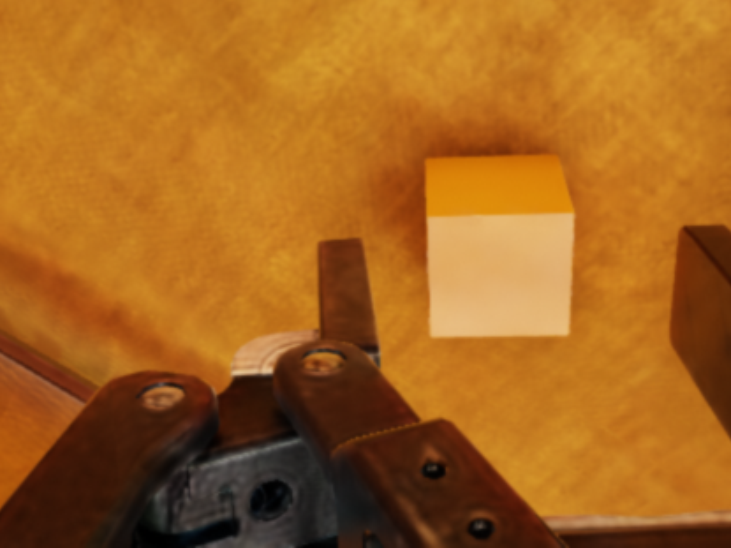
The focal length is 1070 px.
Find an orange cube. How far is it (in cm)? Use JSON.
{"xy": [492, 277], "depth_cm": 18.9}
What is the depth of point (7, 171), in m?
0.22
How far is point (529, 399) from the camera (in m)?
0.23
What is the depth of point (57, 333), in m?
0.24
